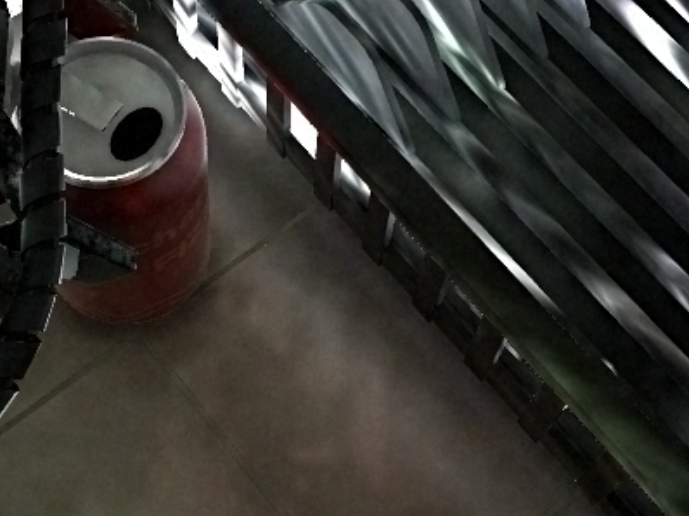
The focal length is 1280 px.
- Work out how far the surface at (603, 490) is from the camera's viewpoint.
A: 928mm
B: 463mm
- B
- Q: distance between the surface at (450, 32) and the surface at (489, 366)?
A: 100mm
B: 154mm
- B
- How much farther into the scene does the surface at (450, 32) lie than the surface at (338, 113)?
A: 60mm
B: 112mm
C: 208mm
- B
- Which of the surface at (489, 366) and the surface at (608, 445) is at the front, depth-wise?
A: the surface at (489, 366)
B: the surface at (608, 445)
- B
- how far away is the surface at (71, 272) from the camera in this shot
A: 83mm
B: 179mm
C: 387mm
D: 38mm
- C
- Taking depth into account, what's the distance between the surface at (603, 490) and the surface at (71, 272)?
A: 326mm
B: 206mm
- B
